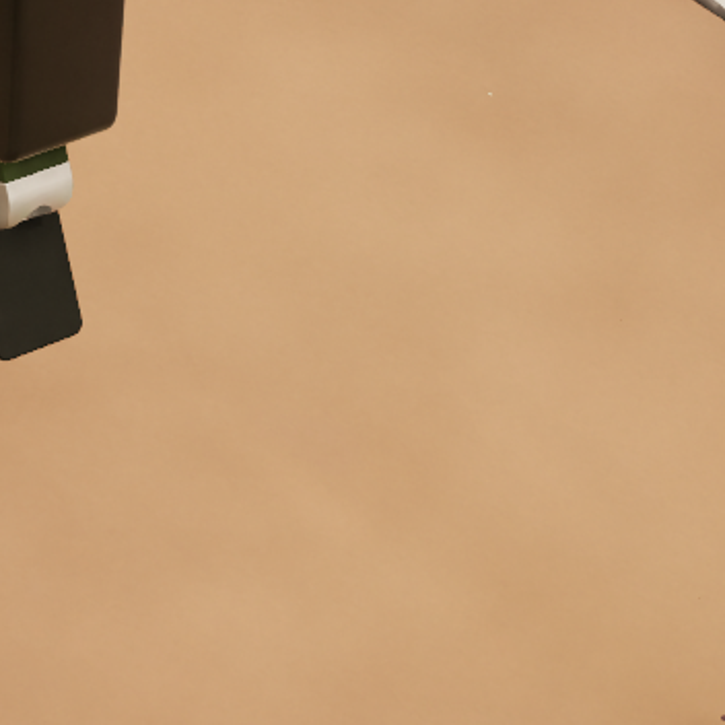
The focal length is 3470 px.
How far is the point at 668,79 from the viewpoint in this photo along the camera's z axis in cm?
138.5

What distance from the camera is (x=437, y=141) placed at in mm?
1328

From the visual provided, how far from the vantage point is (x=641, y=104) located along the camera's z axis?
4.489 ft

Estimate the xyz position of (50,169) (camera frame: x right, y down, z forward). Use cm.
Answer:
(-6.3, -3.9, 69.7)

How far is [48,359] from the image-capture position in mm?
1197

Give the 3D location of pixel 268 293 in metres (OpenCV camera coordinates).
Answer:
(-0.034, -0.025, 1.243)

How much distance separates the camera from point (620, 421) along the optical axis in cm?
121.7

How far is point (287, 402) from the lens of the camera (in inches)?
47.19

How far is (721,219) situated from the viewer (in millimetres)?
1318

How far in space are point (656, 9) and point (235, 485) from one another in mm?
359

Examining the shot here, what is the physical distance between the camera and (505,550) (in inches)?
45.57

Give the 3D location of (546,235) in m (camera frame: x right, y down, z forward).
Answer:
(0.069, -0.047, 1.293)

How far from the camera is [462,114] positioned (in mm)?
1344
